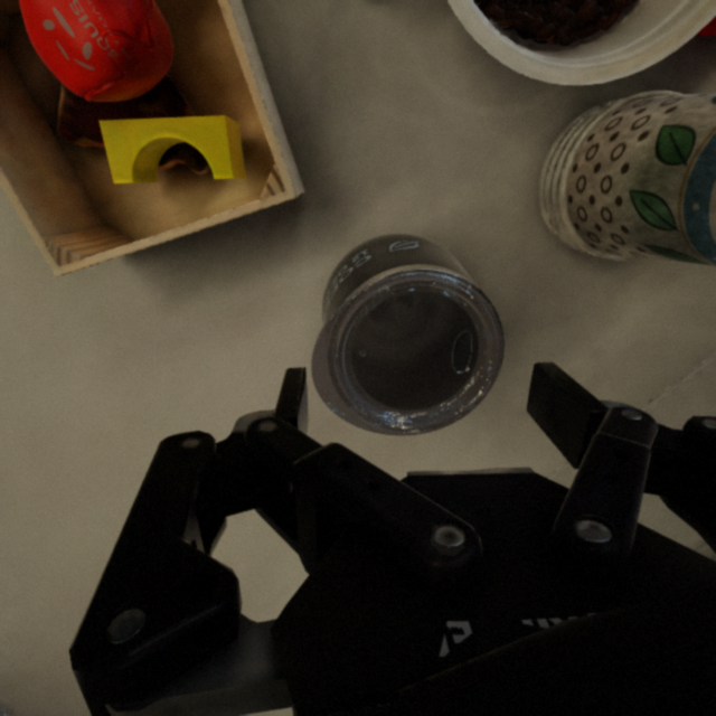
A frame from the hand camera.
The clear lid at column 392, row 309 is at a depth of 0.182m.
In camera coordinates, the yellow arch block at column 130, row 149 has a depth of 0.209m.
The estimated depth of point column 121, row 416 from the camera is 0.324m.
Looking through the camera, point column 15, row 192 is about 0.202m away.
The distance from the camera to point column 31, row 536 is 0.366m.
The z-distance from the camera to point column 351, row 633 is 0.064m.
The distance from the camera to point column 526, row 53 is 0.195m.
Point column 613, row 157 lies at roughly 0.205m from the camera.
